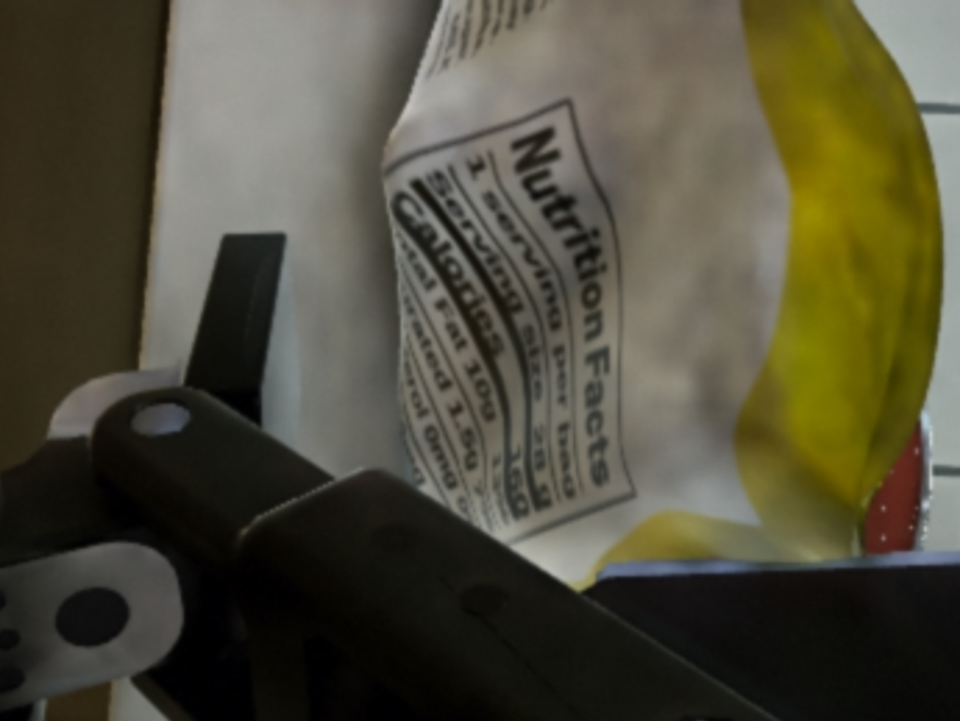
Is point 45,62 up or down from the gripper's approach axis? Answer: down
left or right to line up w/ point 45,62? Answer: left
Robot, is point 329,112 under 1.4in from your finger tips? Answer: no
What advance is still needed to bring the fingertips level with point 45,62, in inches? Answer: roughly 10.2in
